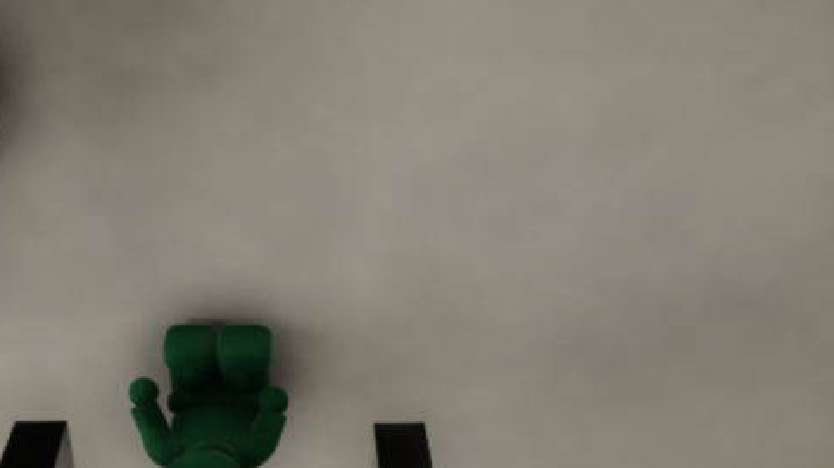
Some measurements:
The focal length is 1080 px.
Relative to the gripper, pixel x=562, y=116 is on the right.
